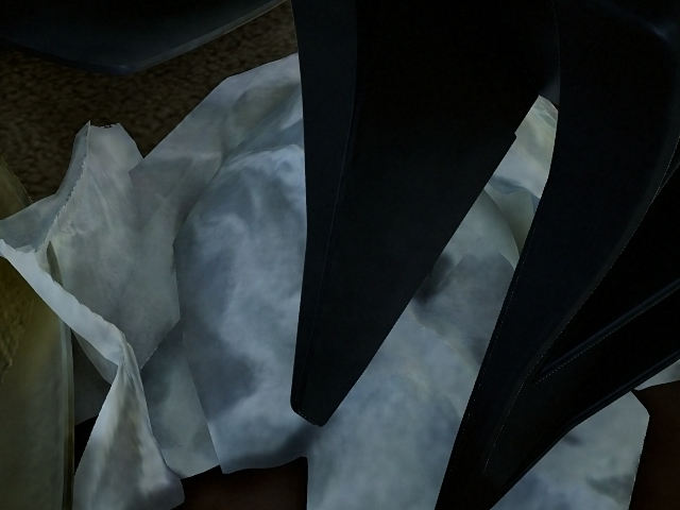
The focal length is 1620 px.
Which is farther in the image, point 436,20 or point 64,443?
point 64,443

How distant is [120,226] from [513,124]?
11.7 cm

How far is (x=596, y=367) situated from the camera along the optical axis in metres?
0.295

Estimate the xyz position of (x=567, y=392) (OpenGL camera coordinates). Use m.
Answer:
(0.041, -0.025, -0.292)

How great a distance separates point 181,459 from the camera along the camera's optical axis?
1.175ft

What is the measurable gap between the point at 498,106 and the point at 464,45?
0.024m

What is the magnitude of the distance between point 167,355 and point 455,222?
0.093m

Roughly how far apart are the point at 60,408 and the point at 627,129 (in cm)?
16.0

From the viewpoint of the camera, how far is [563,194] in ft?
0.814

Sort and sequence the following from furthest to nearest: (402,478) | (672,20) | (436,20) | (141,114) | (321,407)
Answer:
(141,114), (402,478), (321,407), (436,20), (672,20)

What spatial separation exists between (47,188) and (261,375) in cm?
9.7

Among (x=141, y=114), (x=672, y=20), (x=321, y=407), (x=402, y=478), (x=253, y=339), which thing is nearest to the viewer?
(x=672, y=20)

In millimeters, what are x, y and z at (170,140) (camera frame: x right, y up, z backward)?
(-44, 30, -422)

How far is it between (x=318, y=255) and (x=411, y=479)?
73 mm

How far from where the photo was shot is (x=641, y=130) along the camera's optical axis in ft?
0.748

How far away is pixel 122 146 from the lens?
42.8 centimetres

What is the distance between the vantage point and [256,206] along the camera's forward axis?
15.07 inches

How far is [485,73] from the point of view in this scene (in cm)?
30.4

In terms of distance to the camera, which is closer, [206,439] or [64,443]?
[64,443]

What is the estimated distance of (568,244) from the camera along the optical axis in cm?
25.1

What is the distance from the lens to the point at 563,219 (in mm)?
250

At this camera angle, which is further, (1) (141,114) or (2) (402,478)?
(1) (141,114)

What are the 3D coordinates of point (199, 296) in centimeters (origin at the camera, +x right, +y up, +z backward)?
(-3.3, -1.0, -37.7)
